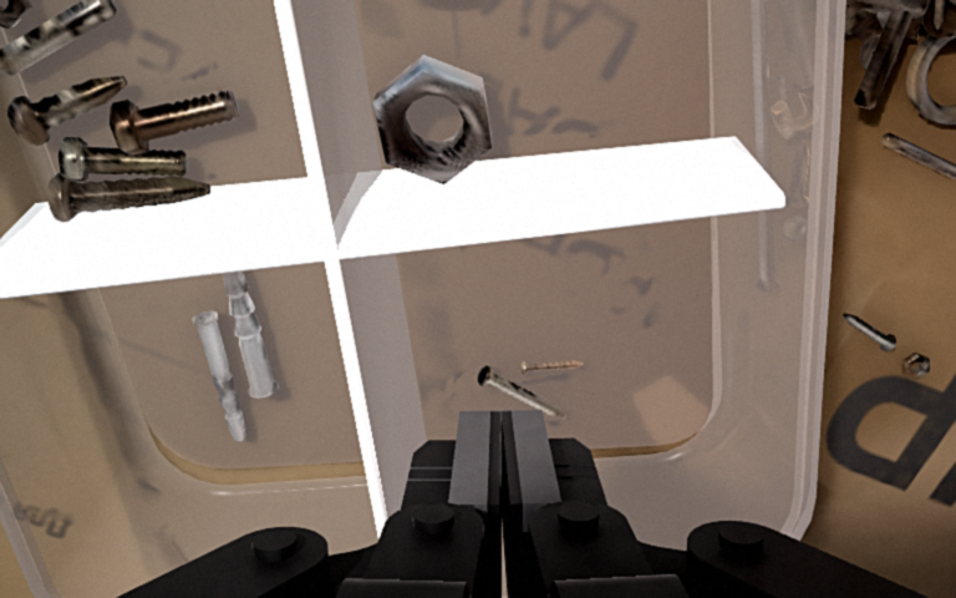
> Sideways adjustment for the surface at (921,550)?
Right by 136 millimeters.
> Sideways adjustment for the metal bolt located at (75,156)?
Left by 100 millimeters.
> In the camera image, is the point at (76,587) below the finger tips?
Yes.
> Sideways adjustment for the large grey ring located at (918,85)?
Right by 102 millimeters.
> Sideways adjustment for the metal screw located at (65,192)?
Left by 104 millimeters.
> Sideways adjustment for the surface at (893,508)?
Right by 123 millimeters.
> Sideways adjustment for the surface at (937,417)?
Right by 130 millimeters.
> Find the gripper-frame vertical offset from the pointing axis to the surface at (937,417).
Down by 36 millimeters.
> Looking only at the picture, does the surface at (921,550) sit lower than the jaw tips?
Yes.
